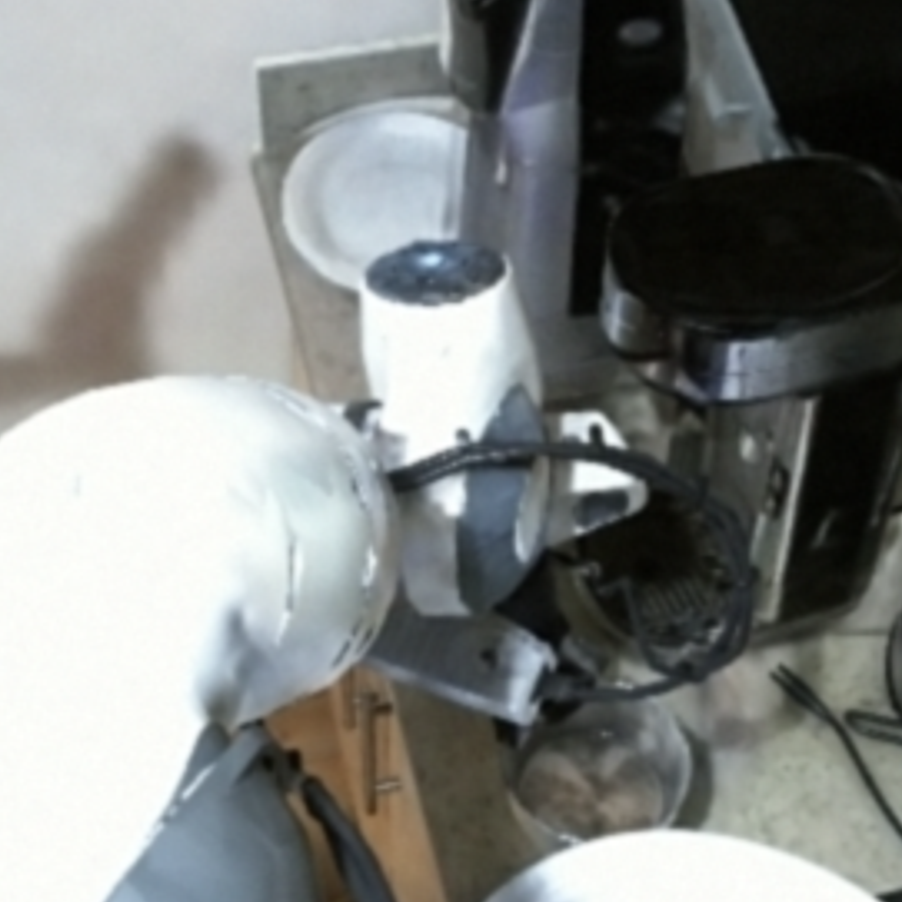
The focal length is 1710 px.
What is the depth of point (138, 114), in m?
1.610
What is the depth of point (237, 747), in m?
0.423
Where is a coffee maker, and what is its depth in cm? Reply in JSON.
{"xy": [767, 371], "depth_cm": 104.0}
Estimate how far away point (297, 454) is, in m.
0.509
